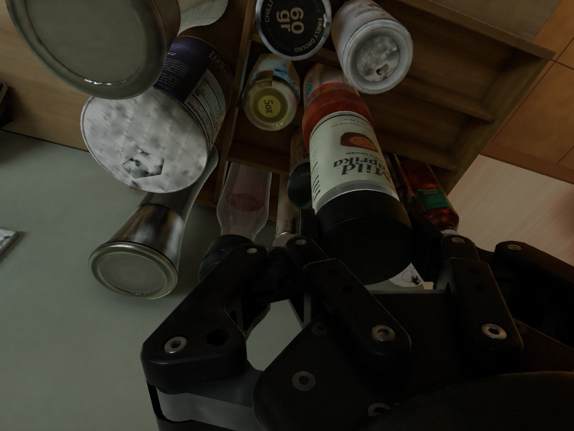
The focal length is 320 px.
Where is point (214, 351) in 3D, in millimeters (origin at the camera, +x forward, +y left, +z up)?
(75, 16, -31)

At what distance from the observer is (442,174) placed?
386mm

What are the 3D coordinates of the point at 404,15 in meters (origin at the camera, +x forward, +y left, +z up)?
(0.297, -0.110, 0.186)

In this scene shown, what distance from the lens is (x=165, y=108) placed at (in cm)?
22.0

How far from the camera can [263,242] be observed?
1.273ft

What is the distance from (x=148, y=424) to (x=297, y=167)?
233 millimetres

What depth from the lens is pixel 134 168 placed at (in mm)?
251

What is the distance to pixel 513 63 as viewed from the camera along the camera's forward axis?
31.1 cm

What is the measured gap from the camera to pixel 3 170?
357 mm

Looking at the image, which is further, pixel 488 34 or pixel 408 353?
pixel 488 34

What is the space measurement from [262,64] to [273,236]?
195 mm

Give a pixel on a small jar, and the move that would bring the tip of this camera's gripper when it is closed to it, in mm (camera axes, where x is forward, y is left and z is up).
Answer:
(280, 97), offset (102, 42, 104)

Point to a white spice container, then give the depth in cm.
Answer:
(356, 42), 21.5 cm

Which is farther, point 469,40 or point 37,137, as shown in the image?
point 37,137

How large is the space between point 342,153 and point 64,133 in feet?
1.231

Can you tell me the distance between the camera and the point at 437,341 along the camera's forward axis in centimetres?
7.9

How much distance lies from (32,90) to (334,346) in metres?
0.441

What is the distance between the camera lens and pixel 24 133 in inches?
15.76

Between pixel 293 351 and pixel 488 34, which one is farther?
pixel 488 34
